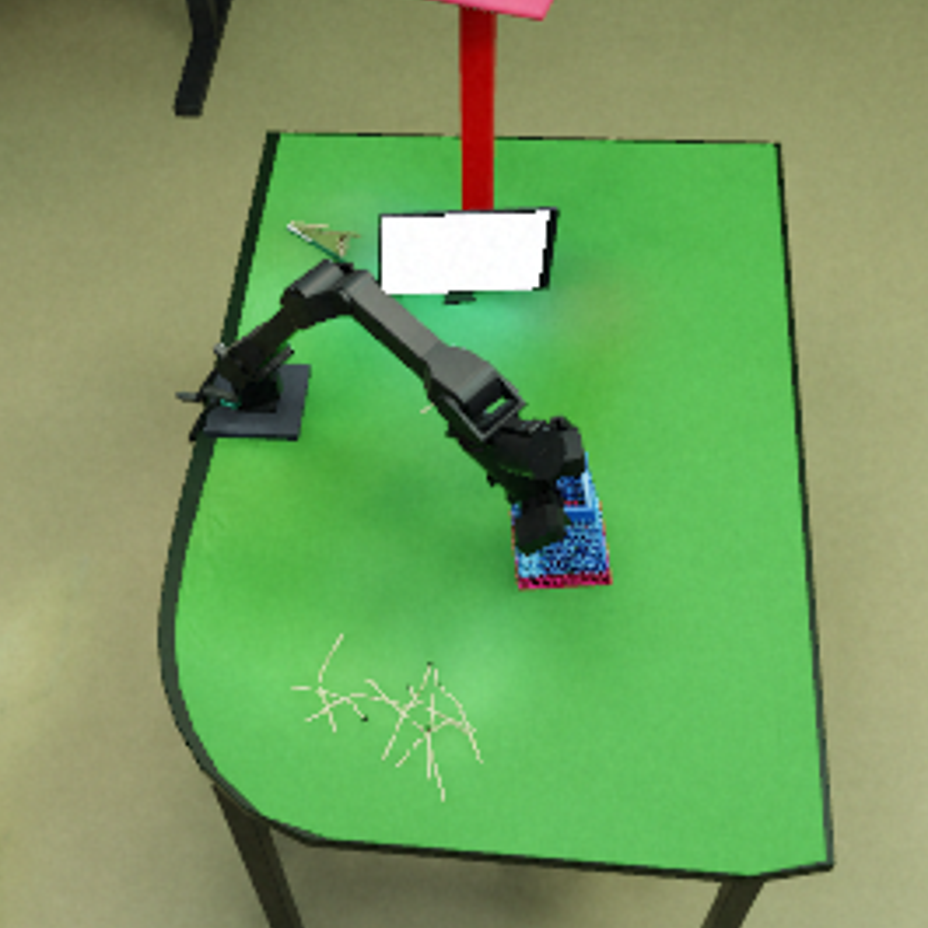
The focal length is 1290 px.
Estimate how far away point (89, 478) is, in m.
2.853
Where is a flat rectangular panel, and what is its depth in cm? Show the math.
Location: (485, 250)
Edges: (378, 259), (553, 253)
Apparent size = sqrt((553 - 378)^2 + (259 - 253)^2) = 175 px
Physical size ≈ 26.7 cm
Distance from the camera = focal length * physical size / apparent size = 1290 * 26.7 / 175 = 196.8 cm
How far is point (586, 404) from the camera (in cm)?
191.1
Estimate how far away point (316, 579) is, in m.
1.777
